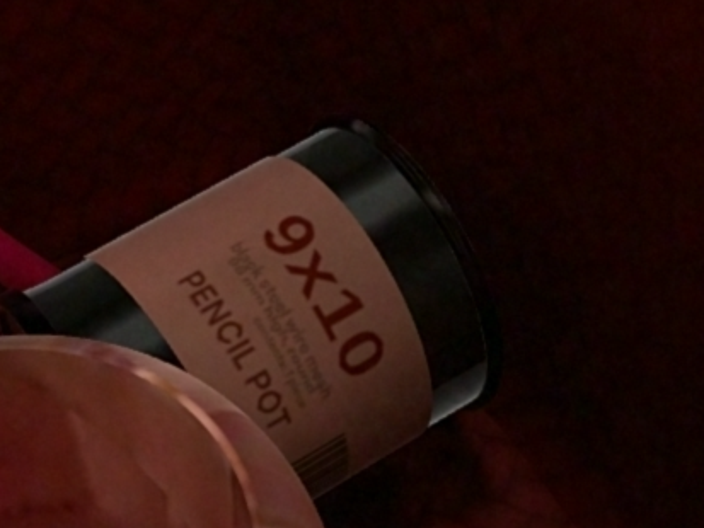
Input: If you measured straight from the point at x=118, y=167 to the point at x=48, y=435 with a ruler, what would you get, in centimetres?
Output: 20.1 cm
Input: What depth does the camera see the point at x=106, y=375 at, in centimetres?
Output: 19.1 cm
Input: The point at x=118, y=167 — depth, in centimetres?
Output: 39.7 cm
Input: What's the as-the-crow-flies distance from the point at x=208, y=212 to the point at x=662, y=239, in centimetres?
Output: 10.5 cm
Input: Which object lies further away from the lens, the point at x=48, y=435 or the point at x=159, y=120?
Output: The point at x=159, y=120
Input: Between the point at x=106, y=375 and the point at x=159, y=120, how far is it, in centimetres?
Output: 20.9 cm
